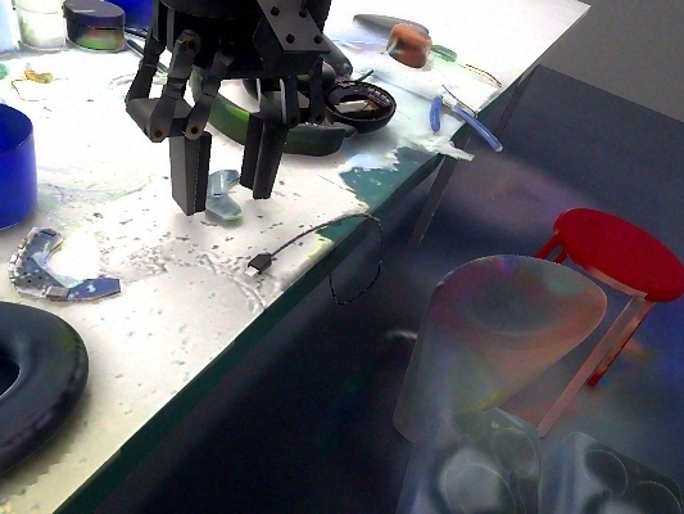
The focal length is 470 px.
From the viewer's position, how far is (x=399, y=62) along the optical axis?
0.698 m

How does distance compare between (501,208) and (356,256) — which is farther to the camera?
(501,208)

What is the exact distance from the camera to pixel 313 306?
1314 millimetres

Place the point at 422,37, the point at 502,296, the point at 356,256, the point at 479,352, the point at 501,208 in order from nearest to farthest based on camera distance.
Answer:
the point at 422,37 → the point at 479,352 → the point at 502,296 → the point at 356,256 → the point at 501,208

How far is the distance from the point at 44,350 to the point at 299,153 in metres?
0.263

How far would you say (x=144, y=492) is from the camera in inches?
33.32

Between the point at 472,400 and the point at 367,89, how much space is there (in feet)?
2.140

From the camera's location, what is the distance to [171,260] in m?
0.273

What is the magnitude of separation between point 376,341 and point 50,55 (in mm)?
1016

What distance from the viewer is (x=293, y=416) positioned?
1041 mm

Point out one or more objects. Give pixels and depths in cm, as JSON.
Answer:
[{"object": "red stool", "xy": [608, 234], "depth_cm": 109.6}, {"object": "grey-brown rounded form", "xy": [517, 309], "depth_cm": 91.6}, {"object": "black usb plug", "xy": [261, 266], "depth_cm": 27.9}]

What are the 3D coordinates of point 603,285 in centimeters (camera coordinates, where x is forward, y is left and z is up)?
(180.1, -99.0, -10.9)

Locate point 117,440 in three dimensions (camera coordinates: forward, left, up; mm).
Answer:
(189, 92, -75)

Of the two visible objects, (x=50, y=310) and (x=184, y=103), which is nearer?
(x=50, y=310)

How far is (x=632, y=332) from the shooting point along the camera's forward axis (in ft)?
4.000

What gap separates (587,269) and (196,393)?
96.5cm

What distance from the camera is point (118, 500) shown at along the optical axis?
2.709 ft

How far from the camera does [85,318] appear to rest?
0.748ft
